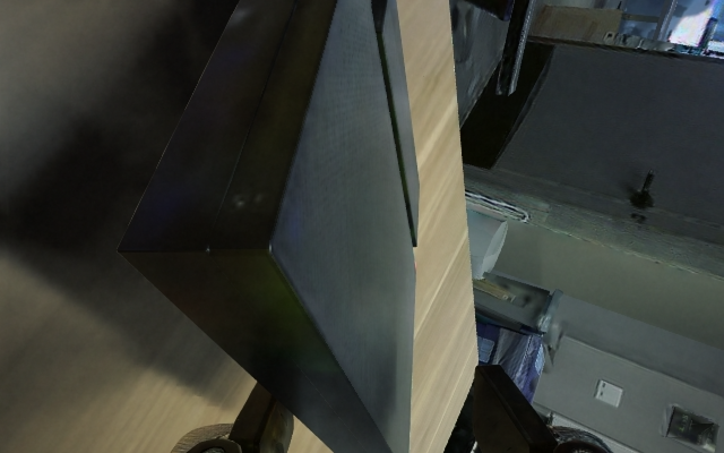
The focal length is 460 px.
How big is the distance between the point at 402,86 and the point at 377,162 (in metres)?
0.075

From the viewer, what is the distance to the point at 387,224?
14.0 cm

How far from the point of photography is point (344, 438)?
13.0 centimetres

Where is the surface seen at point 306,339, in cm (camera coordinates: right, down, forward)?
(-0.9, 1.8, 7.4)

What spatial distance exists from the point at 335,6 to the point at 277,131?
0.035 metres

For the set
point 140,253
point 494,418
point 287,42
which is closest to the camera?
point 140,253

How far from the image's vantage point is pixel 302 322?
68 millimetres

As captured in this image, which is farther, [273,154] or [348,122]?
[348,122]

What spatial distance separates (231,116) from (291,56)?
0.65 inches

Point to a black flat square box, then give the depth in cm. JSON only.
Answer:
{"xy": [298, 188], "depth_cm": 6.3}

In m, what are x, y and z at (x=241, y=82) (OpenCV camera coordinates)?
(-0.019, -0.023, 0.075)

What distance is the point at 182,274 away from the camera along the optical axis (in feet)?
0.199

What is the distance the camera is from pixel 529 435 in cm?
9.8

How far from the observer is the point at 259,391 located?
0.115 m

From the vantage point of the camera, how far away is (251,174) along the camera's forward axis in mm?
61

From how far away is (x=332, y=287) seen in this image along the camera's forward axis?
0.078 meters

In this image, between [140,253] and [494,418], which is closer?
[140,253]

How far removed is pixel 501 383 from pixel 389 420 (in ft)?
0.115
